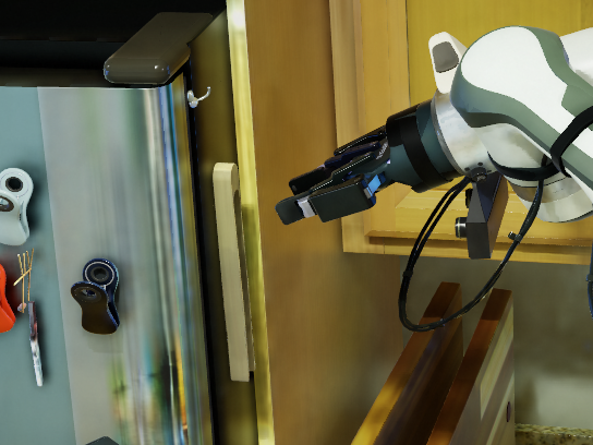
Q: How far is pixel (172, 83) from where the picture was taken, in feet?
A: It's 5.7ft away.
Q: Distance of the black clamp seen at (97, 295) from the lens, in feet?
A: It's about 5.7ft away.
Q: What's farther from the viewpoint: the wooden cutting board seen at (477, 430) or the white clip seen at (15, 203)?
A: It would be the wooden cutting board.
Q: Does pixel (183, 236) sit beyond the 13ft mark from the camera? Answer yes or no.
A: No.
